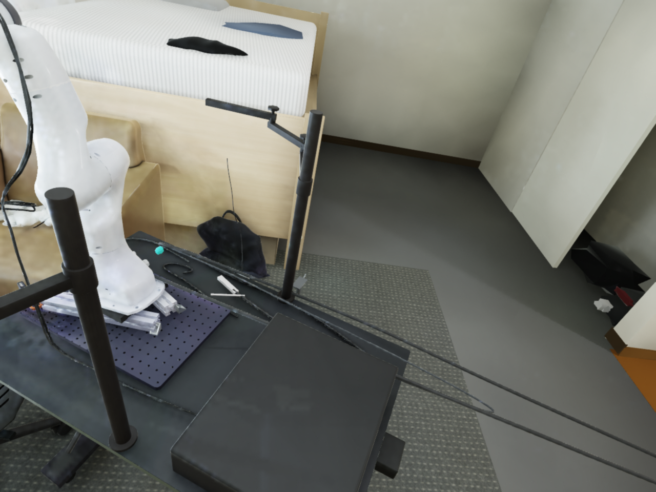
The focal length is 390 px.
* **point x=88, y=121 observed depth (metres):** 1.77
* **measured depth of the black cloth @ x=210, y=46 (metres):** 1.87
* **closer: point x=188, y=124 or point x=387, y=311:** point x=188, y=124
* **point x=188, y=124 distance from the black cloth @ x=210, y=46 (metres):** 0.38
